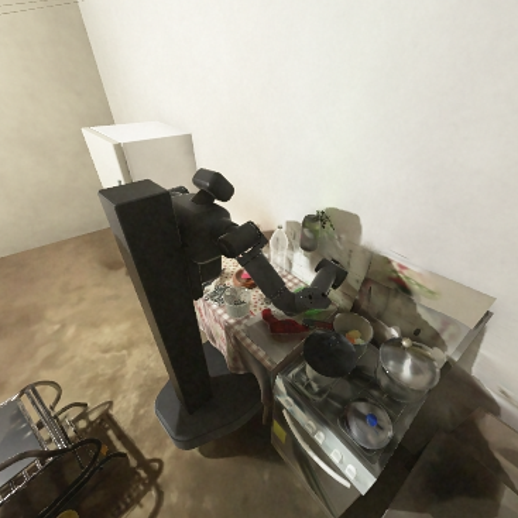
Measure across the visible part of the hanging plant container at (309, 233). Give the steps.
Real size ~ 22.5 cm
Edge pixels: (304, 250), (318, 210)
Size in pixels = sqrt((318 - 304)**2 + (250 - 210)**2) = 42 px
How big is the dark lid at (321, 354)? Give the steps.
Real size ~ 21.0 cm
Edge pixels: (303, 354), (356, 354)
Size in pixels = 356 - 303 = 53 px
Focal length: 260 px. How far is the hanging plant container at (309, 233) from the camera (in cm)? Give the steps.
Distance = focal length * real size / size in pixels = 260 * 22.5 / 42 = 139.3 cm
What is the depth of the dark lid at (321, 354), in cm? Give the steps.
Distance = focal length * real size / size in pixels = 260 * 21.0 / 53 = 103.0 cm
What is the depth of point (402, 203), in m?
1.030
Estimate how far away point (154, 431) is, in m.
1.664
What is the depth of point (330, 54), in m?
0.994
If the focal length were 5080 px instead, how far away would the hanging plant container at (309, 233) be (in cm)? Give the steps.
Distance = focal length * real size / size in pixels = 5080 * 22.5 / 42 = 2721.4 cm
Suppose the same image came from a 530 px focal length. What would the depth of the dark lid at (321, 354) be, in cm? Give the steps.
Distance = focal length * real size / size in pixels = 530 * 21.0 / 53 = 210.0 cm
